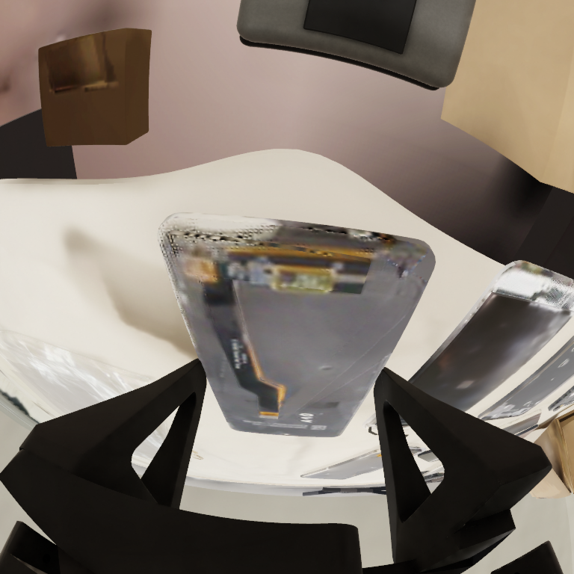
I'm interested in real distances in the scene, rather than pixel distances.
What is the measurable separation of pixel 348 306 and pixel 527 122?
0.542 meters

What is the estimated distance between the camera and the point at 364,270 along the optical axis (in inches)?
2.79

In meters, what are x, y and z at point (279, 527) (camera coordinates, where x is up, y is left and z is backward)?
(-0.036, 0.001, -0.033)

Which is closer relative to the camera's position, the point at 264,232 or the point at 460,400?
the point at 264,232

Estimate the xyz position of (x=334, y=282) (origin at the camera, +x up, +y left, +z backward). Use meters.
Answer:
(0.001, -0.012, -0.074)

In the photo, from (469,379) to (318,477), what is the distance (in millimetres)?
281

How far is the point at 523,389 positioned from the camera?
0.153 metres

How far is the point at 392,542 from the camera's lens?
6.8 cm

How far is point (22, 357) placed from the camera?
135 mm

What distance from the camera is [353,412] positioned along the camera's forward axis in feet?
0.461

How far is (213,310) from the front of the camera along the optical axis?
0.085 m

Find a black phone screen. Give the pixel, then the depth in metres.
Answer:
(474, 355), 0.115 metres

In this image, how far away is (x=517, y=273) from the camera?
0.268ft

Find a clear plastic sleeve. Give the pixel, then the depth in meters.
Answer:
(51, 394), 0.161 meters

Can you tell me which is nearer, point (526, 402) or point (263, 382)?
point (263, 382)

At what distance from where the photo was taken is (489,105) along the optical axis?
0.405 metres

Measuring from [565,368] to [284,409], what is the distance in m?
0.211

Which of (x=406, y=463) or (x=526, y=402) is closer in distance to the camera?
(x=406, y=463)

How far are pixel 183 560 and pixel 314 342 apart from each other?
7.7cm
